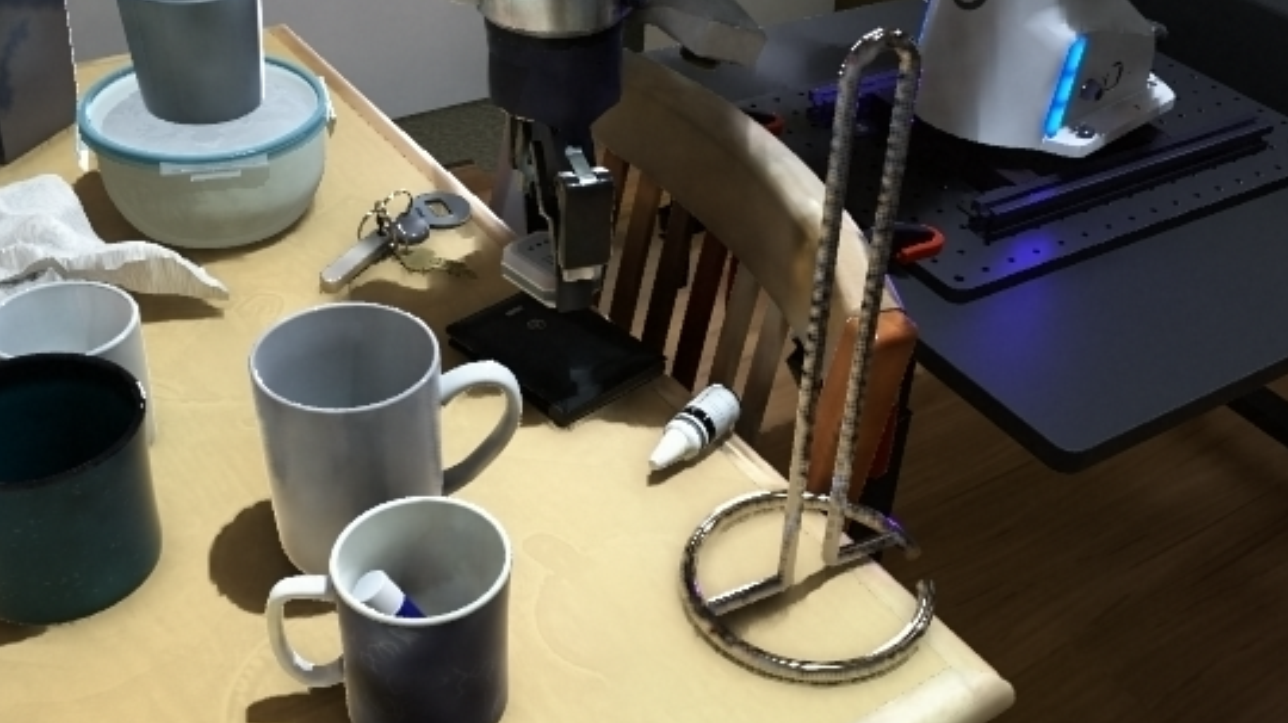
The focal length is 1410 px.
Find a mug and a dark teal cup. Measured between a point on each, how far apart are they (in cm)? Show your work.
Mug: pixel (428, 705), depth: about 61.5 cm
Dark teal cup: pixel (72, 485), depth: about 64.0 cm
Difference in the image plane: about 19.1 cm
Depth difference = 64.0 - 61.5 = 2.5 cm
Straight-line distance = sqrt(difference in the image plane^2 + depth difference^2) = sqrt(19.1^2 + 2.5^2) = 19.3 cm
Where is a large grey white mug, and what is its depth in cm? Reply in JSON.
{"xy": [332, 402], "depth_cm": 73.9}
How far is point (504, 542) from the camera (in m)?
0.624
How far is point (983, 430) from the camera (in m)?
2.122
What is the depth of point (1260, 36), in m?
1.250
